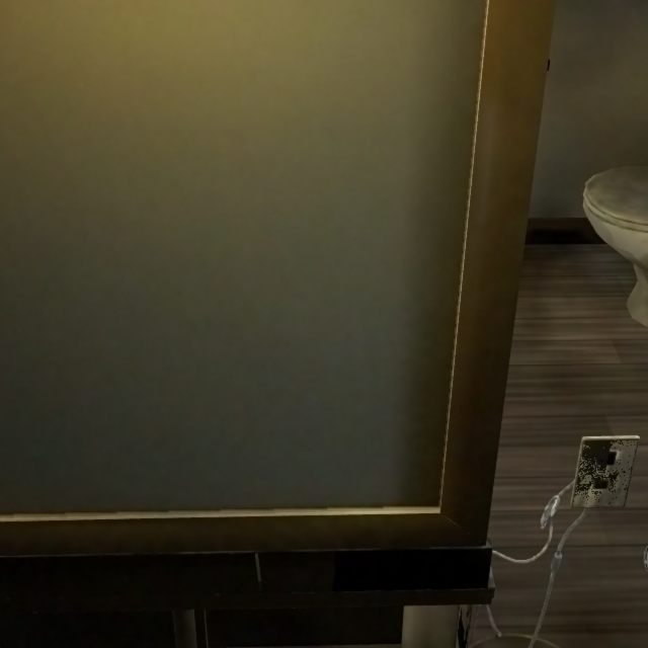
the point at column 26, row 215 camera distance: 3.8 feet
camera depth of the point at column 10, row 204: 3.8 feet
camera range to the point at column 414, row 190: 3.8 feet
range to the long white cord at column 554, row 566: 5.2 feet
